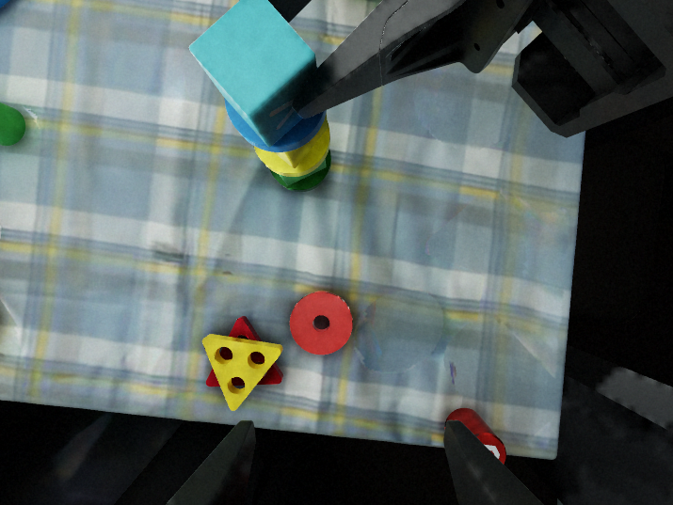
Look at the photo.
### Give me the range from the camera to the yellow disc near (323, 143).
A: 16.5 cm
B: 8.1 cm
A: 16.5 cm

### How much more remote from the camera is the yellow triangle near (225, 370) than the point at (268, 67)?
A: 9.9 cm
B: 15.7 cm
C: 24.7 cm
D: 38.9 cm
A: 9.9 cm

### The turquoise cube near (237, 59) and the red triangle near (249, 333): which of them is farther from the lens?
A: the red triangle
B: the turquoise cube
A: the red triangle

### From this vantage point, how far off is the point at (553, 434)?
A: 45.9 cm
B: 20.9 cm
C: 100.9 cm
B: 20.9 cm

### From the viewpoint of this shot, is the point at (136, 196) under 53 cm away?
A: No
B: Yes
B: Yes

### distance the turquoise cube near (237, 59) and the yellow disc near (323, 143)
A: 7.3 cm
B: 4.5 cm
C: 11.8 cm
A: 7.3 cm

